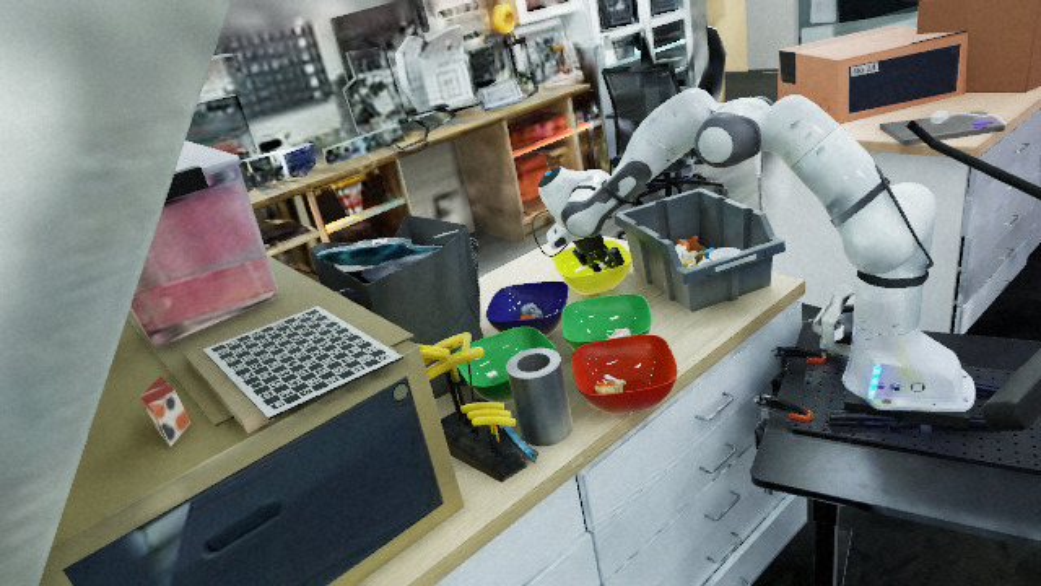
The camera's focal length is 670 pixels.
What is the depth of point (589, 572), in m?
1.314
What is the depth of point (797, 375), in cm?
148.4
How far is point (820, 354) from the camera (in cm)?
149.4
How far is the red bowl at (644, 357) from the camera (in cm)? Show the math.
Real size ≈ 19.9 cm
Opposite edges: (576, 384), (676, 364)
Apparent size = √((676 - 576)² + (384 - 364)²) = 102 px
Distance from the camera = focal length · real size / apparent size = 670 · 19.9 / 102 = 130.7 cm
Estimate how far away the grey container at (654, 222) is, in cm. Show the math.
Real size ≈ 38.1 cm
Opposite edges: (632, 269), (771, 227)
Apparent size = √((771 - 632)² + (269 - 227)²) = 145 px
Distance from the camera = focal length · real size / apparent size = 670 · 38.1 / 145 = 176.0 cm
